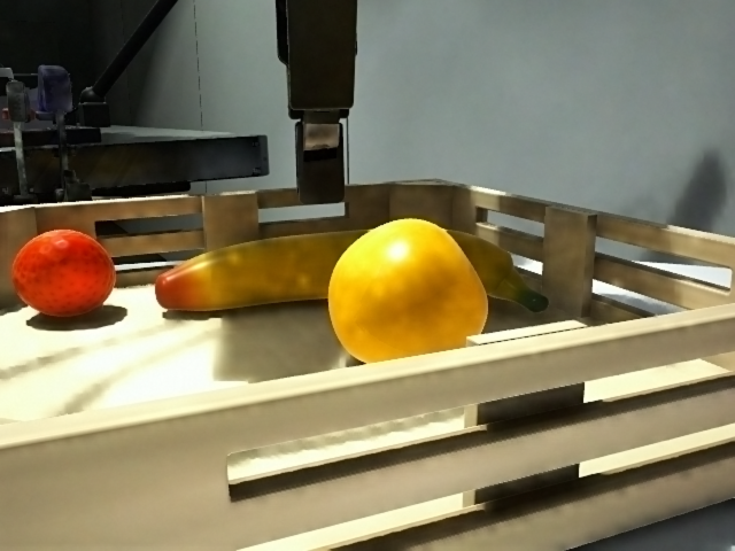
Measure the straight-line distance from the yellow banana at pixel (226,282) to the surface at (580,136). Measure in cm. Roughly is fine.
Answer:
102
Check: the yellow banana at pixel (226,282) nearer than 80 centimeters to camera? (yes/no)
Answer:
yes
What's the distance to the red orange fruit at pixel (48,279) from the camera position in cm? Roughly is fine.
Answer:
33
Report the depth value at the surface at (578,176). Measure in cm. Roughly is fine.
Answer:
126
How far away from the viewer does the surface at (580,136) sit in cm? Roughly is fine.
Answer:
125
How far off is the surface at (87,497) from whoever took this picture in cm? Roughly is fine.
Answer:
13
